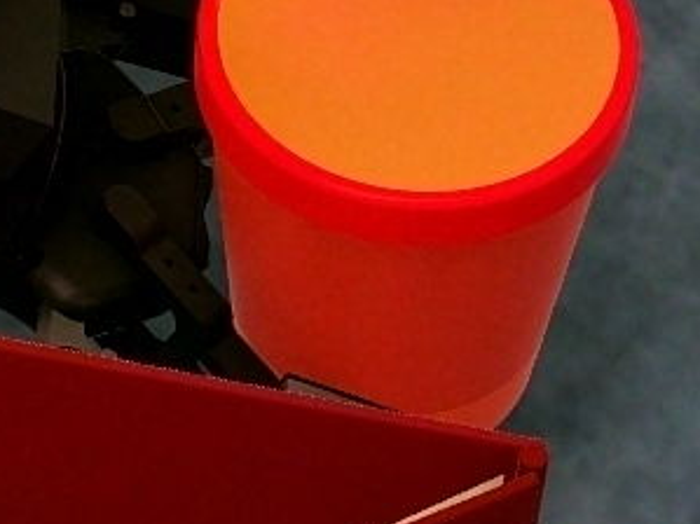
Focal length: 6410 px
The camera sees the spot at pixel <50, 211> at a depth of 162 cm.
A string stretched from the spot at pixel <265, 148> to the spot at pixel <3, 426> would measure 15 cm.
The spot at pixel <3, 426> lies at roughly 145 cm from the camera.
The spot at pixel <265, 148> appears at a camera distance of 157 cm.
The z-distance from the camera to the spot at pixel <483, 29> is 160 cm.
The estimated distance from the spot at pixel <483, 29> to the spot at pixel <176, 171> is 10 cm.
